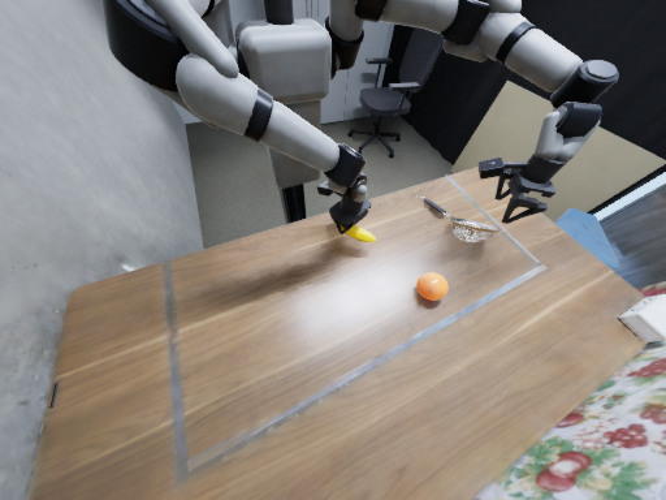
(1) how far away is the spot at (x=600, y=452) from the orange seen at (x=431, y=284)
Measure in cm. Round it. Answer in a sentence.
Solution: The actual distance between the orange seen at (x=431, y=284) and the spot at (x=600, y=452) is close to 36 cm.
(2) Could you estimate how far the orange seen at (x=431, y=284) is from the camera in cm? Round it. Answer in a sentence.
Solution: The depth of the orange seen at (x=431, y=284) is 53 cm.
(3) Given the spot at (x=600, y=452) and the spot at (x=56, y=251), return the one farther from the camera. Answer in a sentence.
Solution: Between the spot at (x=600, y=452) and the spot at (x=56, y=251), the more distant from the lens is the spot at (x=56, y=251).
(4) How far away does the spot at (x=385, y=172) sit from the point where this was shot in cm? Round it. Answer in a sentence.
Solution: The distance from the camera to the spot at (x=385, y=172) comes out to 222 cm.
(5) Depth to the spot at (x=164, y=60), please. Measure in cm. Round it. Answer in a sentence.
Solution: Measured from the camera, the spot at (x=164, y=60) is 23 cm away.
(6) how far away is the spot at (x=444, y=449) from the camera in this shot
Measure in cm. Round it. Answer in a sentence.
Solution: From the lens, the spot at (x=444, y=449) is about 41 cm away.
